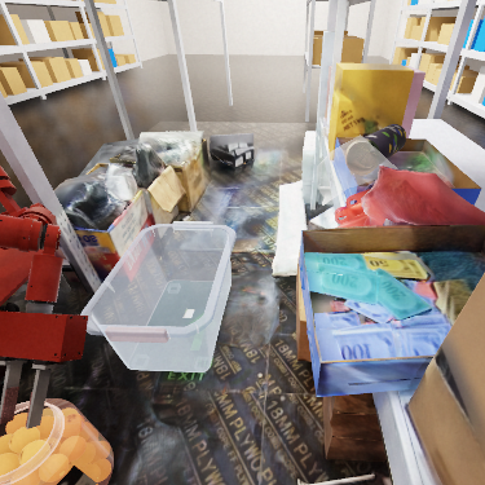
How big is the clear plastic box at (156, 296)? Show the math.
True size ~ 45.2 cm
Endpoints: (137, 369), (176, 221)
Apparent size = sqrt((176 - 137)**2 + (369 - 221)**2) = 153 px
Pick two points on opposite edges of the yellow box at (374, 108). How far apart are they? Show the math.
True size ~ 19.7 cm
Endpoints: (331, 104), (404, 112)
Apparent size = sqrt((404 - 331)**2 + (112 - 104)**2) = 73 px
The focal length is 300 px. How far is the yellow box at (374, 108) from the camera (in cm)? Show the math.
Distance from the camera = focal length * true size / apparent size = 300 * 19.7 / 73 = 81.0 cm
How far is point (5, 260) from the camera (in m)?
0.767
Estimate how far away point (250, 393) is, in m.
0.769
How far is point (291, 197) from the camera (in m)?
1.540
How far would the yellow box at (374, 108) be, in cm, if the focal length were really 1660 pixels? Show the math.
Distance from the camera = focal length * true size / apparent size = 1660 * 19.7 / 73 = 448.0 cm
